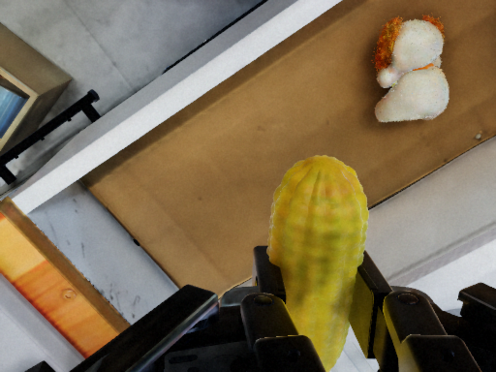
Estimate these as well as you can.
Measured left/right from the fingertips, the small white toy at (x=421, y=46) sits 8.0 centimeters to the right.
